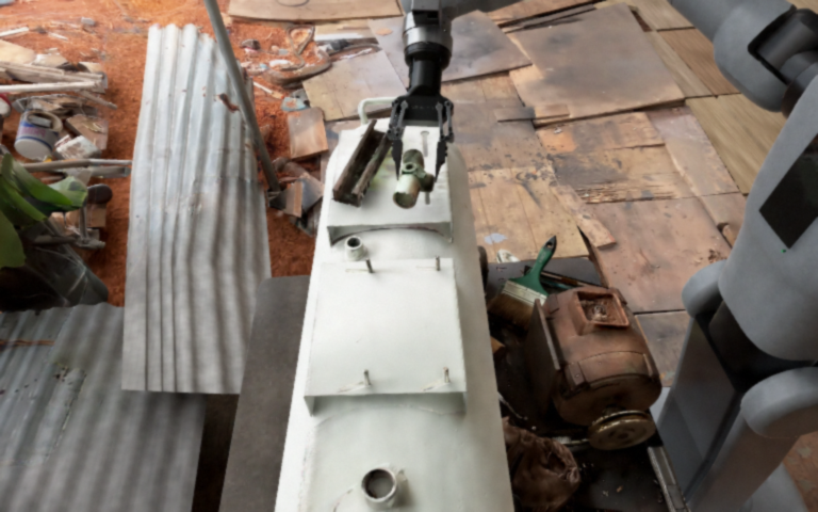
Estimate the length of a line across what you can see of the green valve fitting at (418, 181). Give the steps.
Physical size: about 5.3 cm
Endpoints: (399, 176), (434, 185)
Size in the image = sqrt((434 - 399)^2 + (185 - 176)^2) = 36 px
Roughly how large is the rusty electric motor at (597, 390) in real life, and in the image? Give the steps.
Physical size: about 26.8 cm
Endpoints: (573, 289), (612, 448)
Size in the image = sqrt((612 - 573)^2 + (448 - 289)^2) = 164 px
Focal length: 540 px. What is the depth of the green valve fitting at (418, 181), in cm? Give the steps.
Distance = focal length * physical size / size in the image = 540 * 5.3 / 36 = 79.5 cm
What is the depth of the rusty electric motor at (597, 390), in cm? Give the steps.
Distance = focal length * physical size / size in the image = 540 * 26.8 / 164 = 88.2 cm
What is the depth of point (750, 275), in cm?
75.2
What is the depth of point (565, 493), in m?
0.804
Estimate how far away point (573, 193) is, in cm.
241.8
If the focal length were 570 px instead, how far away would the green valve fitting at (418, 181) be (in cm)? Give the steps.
Distance = focal length * physical size / size in the image = 570 * 5.3 / 36 = 83.9 cm
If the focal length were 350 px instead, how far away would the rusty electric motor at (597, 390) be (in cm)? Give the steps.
Distance = focal length * physical size / size in the image = 350 * 26.8 / 164 = 57.2 cm
